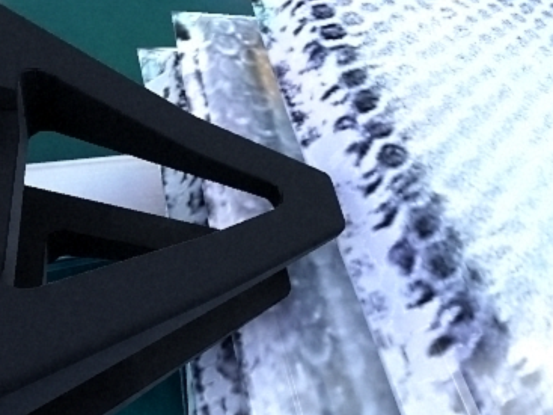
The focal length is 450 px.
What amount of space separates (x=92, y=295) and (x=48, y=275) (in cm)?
14.2

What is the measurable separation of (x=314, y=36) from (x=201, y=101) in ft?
0.159

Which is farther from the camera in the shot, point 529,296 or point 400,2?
point 400,2

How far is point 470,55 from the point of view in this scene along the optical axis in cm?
14.7

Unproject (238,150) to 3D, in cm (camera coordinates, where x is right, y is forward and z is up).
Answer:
(-0.7, 9.3, 1.3)

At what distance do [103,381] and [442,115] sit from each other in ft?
0.365

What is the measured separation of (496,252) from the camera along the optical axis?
113 mm

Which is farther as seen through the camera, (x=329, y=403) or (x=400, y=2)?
(x=400, y=2)

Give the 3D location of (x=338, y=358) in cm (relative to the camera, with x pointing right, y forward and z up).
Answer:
(1.8, 13.1, -4.0)

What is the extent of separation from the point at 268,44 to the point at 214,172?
0.224ft

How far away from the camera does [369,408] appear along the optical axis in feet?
0.420

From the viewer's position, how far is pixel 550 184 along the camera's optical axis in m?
0.126

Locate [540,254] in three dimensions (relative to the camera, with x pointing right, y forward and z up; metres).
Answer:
(0.070, 0.115, -0.012)

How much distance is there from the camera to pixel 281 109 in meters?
0.161

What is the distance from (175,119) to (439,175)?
0.073 meters

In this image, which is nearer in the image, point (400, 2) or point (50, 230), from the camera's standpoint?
point (50, 230)

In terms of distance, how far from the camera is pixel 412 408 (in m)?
0.101

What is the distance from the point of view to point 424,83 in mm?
137

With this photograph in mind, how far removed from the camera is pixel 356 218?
11.7 cm

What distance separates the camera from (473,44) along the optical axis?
0.494 feet
